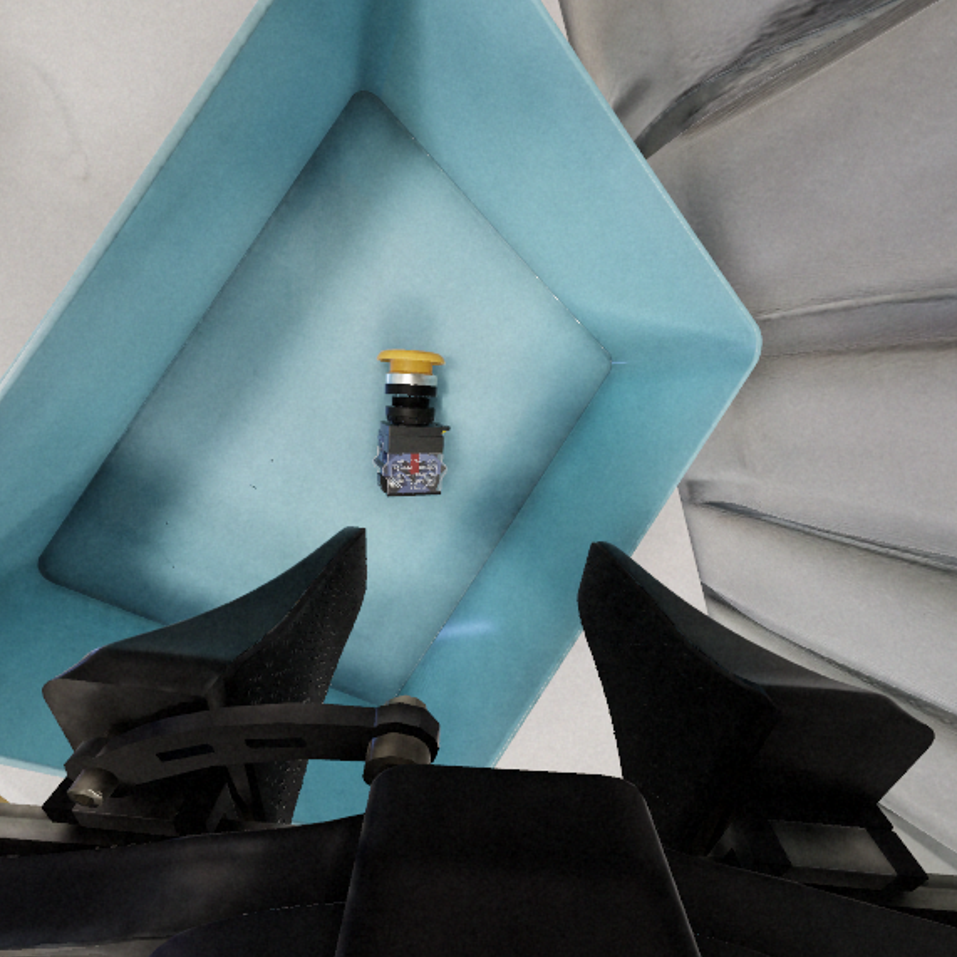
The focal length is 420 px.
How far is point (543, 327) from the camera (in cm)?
27.9
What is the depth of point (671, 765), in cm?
7.4
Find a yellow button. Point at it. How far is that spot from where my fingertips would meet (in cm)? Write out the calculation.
Where the fingertips would meet: pixel (478, 557), depth ≈ 12.5 cm
Yellow button: pixel (408, 461), depth ≈ 23.6 cm
Ahead = object depth − fingertip depth = 23.6 − 12.5 = 11.1 cm
Right of the fingertips ≈ -3.3 cm
Down from the fingertips ≈ -4.1 cm
Total distance = √(ahead² + right² + down²) = √(11.1² + (-3.3)² + (-4.1)²) = 12.3 cm
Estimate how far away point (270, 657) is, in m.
0.07
